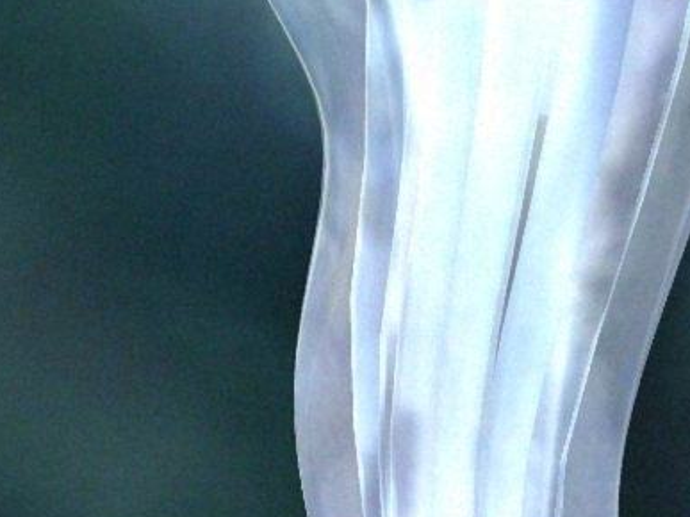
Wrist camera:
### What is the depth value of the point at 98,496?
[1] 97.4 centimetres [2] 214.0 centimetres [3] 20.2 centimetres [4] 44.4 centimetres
[3] 20.2 centimetres

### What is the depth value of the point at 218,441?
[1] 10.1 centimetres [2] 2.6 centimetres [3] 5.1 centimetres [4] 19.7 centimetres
[4] 19.7 centimetres

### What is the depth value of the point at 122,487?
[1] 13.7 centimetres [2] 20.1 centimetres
[2] 20.1 centimetres

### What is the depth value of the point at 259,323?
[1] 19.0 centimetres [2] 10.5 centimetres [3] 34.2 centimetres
[1] 19.0 centimetres

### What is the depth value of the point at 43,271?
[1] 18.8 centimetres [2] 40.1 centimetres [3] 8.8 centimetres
[1] 18.8 centimetres

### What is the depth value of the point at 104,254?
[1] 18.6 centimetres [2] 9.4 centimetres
[1] 18.6 centimetres

